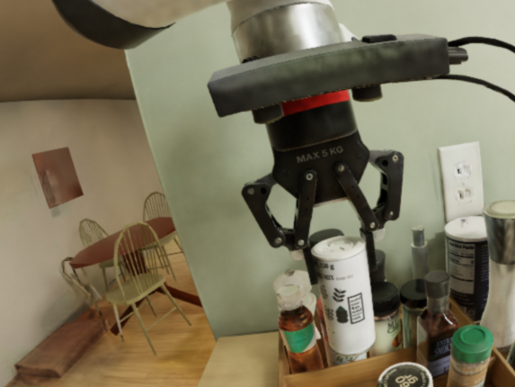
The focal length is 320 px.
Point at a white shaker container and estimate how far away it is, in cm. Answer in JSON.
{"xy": [347, 292], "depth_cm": 26.4}
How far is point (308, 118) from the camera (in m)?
0.215
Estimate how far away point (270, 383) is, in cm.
41.9
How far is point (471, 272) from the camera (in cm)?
35.8
